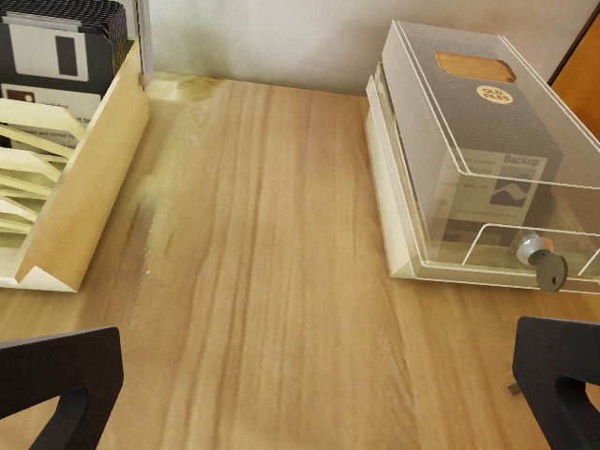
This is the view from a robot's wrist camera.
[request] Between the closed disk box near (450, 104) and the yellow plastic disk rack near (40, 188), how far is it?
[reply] ~27.9 centimeters
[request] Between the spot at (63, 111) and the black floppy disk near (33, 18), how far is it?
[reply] ~10.7 centimeters
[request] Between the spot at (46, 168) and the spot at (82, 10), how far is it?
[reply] ~15.2 centimeters
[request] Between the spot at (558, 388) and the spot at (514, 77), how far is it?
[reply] ~29.5 centimeters
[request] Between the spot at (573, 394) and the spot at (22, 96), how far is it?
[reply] ~36.9 centimeters
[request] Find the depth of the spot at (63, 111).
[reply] ~23.8 centimeters
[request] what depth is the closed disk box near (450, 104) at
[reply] ~26.0 centimeters
